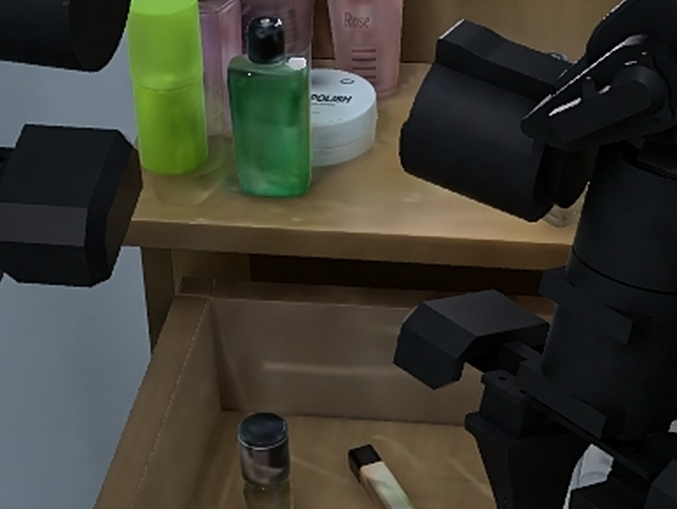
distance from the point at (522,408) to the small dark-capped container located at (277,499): 0.2 metres
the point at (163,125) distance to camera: 1.2 metres
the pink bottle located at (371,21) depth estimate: 1.3 metres
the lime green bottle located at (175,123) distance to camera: 1.2 metres
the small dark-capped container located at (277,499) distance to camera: 1.2 metres
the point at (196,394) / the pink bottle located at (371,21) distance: 0.2 metres
